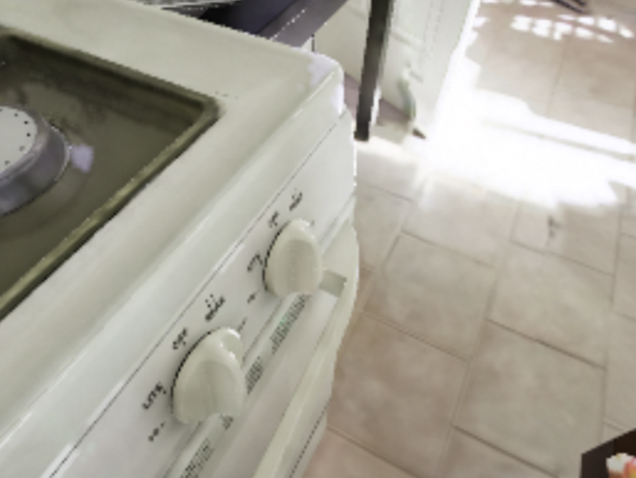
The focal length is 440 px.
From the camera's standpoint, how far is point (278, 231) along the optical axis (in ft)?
0.909

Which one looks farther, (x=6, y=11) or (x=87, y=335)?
(x=6, y=11)

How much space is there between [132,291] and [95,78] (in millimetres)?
213

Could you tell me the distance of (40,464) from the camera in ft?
0.561

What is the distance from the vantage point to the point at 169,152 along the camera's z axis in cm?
25.8

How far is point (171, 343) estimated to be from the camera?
216mm

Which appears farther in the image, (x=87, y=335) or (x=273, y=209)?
(x=273, y=209)

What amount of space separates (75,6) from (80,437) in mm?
335

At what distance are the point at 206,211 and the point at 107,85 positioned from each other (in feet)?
0.575

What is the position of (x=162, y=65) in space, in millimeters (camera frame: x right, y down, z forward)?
(-115, -126, 312)

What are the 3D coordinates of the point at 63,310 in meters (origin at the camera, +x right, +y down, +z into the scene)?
(-0.107, 0.029, 0.180)

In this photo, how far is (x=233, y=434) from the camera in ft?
1.118

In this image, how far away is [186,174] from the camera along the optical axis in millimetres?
232

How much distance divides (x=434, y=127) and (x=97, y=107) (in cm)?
148.6

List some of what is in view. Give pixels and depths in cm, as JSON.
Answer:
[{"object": "stove knob", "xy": [290, 276], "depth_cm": 28.9}]

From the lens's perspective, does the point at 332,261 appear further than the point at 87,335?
Yes

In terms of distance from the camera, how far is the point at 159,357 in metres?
0.211

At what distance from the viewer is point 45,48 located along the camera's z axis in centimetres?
32.8
